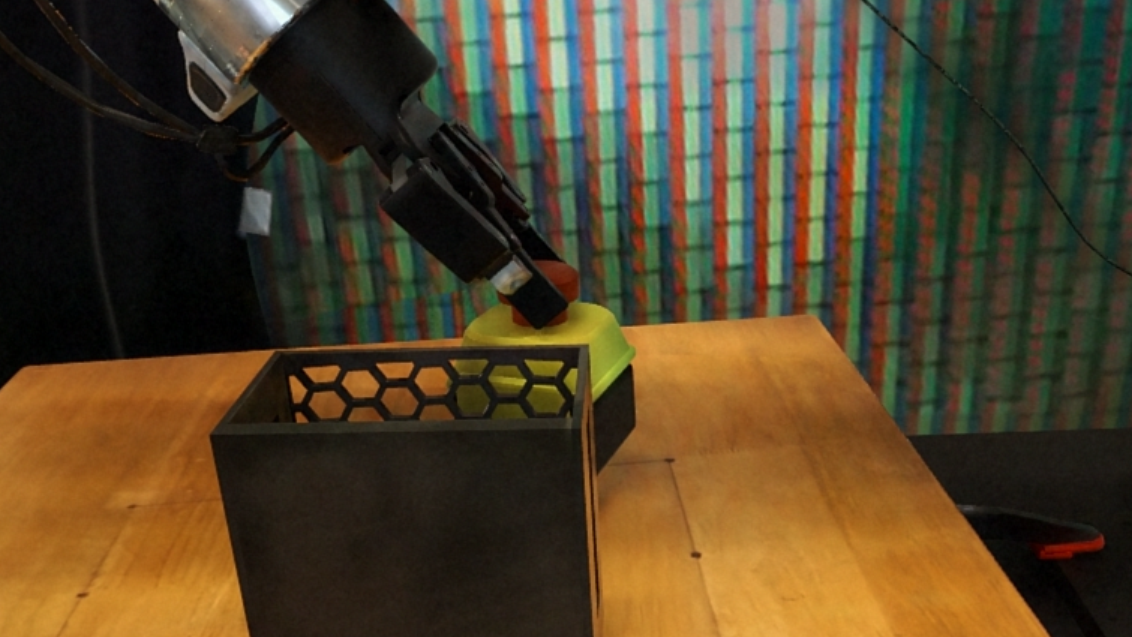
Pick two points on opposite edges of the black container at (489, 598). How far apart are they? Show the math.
Real size ≈ 13.7 cm
Opposite edges: (229, 540), (599, 532)
Apparent size = √((599 - 229)² + (540 - 532)²) = 370 px
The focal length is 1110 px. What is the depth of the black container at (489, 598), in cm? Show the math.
Depth = focal length × real size / apparent size = 1110 × 13.7 / 370 = 41.1 cm
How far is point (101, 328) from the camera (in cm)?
95.7
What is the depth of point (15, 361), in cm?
96.6
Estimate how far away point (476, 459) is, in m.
0.39
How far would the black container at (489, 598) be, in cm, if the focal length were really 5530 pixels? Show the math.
Depth = focal length × real size / apparent size = 5530 × 13.7 / 370 = 204.8 cm
